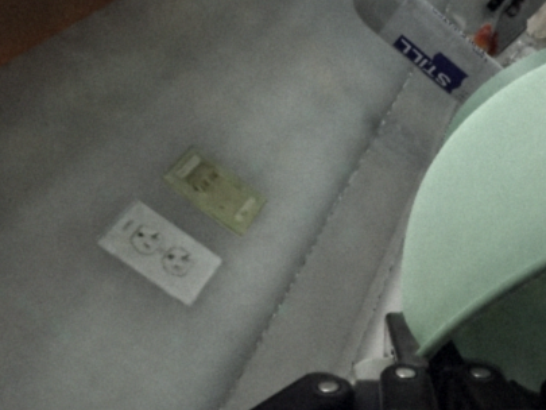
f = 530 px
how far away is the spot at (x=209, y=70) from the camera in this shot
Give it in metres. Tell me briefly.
The spot at (x=209, y=70) sits 0.737 m from the camera.
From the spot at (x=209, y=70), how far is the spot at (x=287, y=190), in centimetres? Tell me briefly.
distance from the spot at (x=209, y=70) to the spot at (x=287, y=190) is roughly 20.2 cm
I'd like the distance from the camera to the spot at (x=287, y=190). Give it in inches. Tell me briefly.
The spot at (x=287, y=190) lies at roughly 27.2 in from the camera.
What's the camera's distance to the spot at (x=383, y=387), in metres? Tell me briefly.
The distance from the camera to the spot at (x=383, y=387) is 0.115 m.
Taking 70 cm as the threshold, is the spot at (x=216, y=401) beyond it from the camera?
No
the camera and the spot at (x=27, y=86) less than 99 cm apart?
Yes
